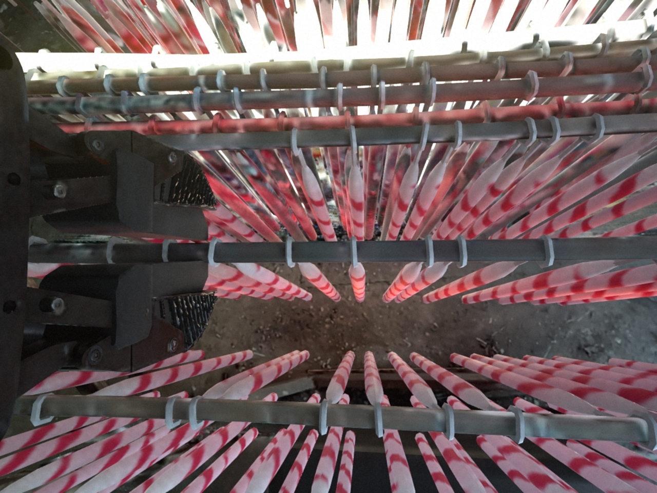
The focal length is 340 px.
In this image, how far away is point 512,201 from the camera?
0.28m

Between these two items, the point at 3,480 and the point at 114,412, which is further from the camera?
the point at 3,480

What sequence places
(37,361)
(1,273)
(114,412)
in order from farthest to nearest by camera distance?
(114,412)
(37,361)
(1,273)

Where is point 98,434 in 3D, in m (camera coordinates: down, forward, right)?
(0.178, 0.324, -0.219)

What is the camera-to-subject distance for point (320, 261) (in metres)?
0.18

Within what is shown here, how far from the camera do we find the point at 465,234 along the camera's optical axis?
400 millimetres

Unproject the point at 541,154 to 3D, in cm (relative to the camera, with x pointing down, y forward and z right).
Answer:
(-7.8, 29.0, 18.1)

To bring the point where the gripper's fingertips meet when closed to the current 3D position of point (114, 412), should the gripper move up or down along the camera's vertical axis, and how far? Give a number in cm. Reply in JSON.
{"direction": "down", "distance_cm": 8.2}

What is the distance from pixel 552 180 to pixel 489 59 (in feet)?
0.59

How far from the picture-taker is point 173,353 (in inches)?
5.48

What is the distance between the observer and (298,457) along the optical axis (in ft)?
1.21

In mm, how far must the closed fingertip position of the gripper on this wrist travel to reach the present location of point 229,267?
73

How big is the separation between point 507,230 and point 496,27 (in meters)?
0.21

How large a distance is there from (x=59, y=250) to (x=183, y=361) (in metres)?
0.29

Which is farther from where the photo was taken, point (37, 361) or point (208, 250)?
point (208, 250)

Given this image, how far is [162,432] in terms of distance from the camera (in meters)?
0.46

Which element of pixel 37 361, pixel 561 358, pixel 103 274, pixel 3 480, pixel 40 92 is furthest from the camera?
pixel 561 358

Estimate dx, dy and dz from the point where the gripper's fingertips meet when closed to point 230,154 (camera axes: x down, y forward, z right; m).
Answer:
(-0.072, 0.069, -0.003)

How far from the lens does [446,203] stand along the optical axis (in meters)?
0.36

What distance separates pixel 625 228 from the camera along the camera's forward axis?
1.257 ft

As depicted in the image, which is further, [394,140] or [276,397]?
[276,397]

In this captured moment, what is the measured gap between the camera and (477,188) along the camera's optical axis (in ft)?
0.85

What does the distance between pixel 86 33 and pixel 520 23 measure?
38.8 cm

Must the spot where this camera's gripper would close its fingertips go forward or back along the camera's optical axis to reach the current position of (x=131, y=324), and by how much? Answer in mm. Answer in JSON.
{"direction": "back", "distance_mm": 77}

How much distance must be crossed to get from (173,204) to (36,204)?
0.195 ft

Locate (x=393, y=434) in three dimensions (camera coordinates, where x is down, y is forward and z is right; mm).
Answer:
(164, 296, 56)

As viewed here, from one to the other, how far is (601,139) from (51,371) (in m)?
0.38
